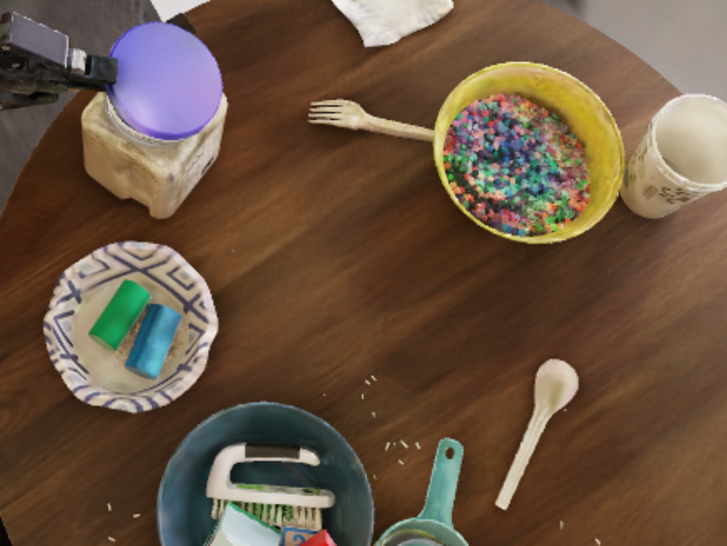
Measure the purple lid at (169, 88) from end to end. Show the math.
Actual size ≈ 10.0 cm
Opposite edges: (119, 38), (206, 125)
Size in the image = √((206 − 119)² + (125 − 38)²) = 123 px
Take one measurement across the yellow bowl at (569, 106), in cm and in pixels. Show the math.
Actual size ≈ 17.7 cm
Opposite edges: (459, 83), (597, 222)
Size in the image = √((597 − 459)² + (222 − 83)²) = 196 px
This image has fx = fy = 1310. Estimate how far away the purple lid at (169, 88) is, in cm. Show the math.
Depth = focal length × actual size ÷ size in the image = 1310 × 10.0 ÷ 123 = 106.5 cm
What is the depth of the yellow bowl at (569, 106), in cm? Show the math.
Depth = focal length × actual size ÷ size in the image = 1310 × 17.7 ÷ 196 = 118.3 cm
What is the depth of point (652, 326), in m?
1.210
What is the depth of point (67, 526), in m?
1.105
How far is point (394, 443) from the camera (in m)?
1.151
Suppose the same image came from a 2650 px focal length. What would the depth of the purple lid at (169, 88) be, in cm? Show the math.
Depth = focal length × actual size ÷ size in the image = 2650 × 10.0 ÷ 123 = 215.4 cm
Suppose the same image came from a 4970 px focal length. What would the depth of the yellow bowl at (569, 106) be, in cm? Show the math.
Depth = focal length × actual size ÷ size in the image = 4970 × 17.7 ÷ 196 = 448.8 cm
